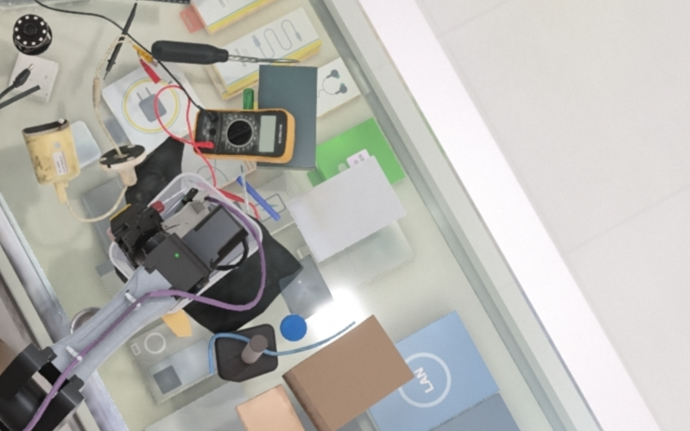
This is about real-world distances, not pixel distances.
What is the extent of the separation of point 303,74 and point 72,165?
35.8 cm

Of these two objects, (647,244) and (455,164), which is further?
(647,244)

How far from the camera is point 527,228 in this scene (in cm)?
244.1

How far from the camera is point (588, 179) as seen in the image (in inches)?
129.76

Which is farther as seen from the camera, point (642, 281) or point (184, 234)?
point (642, 281)

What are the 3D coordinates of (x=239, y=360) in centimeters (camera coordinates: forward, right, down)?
(235.1, -14.9, 20.6)

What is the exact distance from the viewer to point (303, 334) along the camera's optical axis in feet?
7.742

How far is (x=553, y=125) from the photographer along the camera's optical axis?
10.842 feet

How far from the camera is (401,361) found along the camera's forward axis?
220.2 cm

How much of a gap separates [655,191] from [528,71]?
13.72 inches

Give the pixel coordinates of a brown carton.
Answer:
(332, 384)

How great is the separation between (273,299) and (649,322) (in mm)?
1131

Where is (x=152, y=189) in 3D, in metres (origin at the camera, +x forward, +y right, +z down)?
(2.384, -0.277, -0.038)

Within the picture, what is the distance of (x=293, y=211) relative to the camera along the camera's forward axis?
2406 mm

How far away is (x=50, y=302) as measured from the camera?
2.357 m

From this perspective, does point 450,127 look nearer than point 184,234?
No

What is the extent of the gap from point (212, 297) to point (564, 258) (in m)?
1.101

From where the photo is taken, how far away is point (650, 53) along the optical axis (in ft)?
10.978
